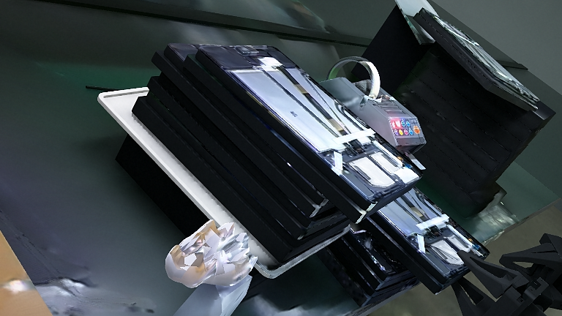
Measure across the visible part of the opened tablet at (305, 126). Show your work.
Actual size ≈ 24.7 cm
Edge pixels: (211, 46), (392, 201)
Apparent size = √((392 - 211)² + (201 - 46)²) = 238 px
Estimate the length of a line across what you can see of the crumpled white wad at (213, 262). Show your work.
Actual size ≈ 5.5 cm
Edge pixels: (192, 234), (230, 285)
Apparent size = √((230 - 192)² + (285 - 234)²) = 64 px
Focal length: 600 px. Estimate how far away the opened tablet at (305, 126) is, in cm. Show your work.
Distance from the camera = focal length × actual size / apparent size = 600 × 24.7 / 238 = 62.3 cm
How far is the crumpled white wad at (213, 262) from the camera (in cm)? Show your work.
Distance from the camera = focal length × actual size / apparent size = 600 × 5.5 / 64 = 51.6 cm
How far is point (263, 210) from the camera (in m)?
0.606
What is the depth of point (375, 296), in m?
0.751
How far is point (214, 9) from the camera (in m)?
1.342
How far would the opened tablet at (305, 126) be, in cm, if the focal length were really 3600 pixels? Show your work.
Distance from the camera = focal length × actual size / apparent size = 3600 × 24.7 / 238 = 373.6 cm
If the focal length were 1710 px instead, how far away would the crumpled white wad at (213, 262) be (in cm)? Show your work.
Distance from the camera = focal length × actual size / apparent size = 1710 × 5.5 / 64 = 147.0 cm
